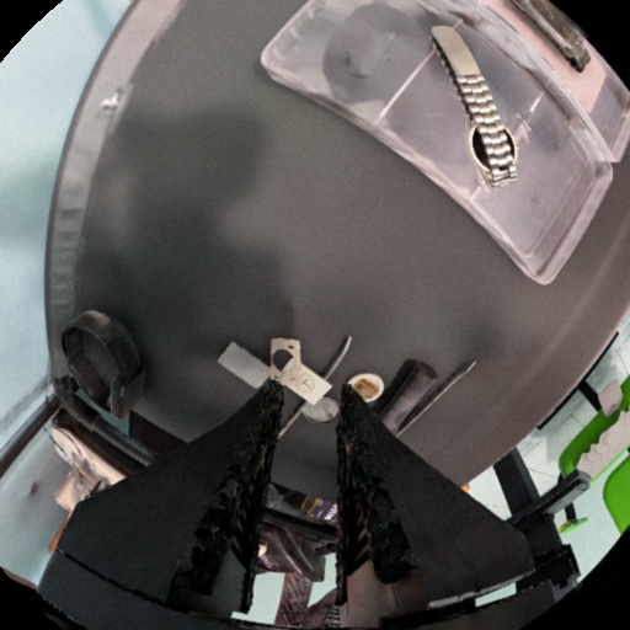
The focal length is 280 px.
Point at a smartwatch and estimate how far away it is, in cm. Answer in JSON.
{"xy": [117, 343], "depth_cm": 14.1}
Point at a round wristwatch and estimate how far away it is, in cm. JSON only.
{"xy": [460, 67], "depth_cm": 7.4}
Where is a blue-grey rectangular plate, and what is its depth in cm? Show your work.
Location: (254, 372)
Endpoints: (224, 350), (265, 379)
Apparent size = sqrt((265 - 224)^2 + (379 - 350)^2) = 50 px
Actual size: about 2.9 cm
Distance from the camera = focal length * actual size / apparent size = 280 * 2.9 / 50 = 16.2 cm
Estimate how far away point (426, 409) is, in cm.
15.8
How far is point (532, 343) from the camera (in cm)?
13.9
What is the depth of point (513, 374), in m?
0.149
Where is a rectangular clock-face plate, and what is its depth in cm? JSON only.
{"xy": [313, 391], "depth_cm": 15.6}
